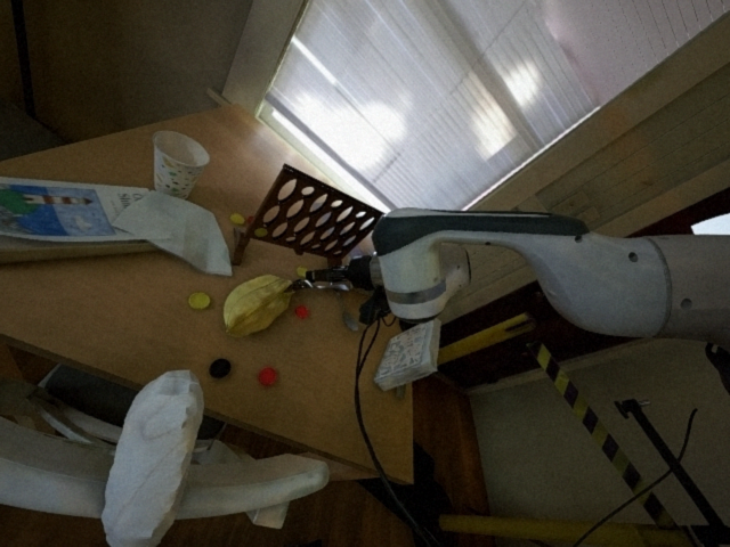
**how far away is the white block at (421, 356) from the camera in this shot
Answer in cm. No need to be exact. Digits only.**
55

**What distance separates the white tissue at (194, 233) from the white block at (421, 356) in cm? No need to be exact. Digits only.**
55

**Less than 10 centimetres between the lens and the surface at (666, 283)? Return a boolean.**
false

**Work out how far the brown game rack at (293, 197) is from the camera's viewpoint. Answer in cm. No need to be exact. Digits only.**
48

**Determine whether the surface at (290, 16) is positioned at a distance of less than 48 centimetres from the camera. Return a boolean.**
false

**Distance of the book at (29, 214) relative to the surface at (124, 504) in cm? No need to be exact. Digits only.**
42

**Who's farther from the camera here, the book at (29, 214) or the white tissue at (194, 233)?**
white tissue

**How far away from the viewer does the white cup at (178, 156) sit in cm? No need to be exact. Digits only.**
51

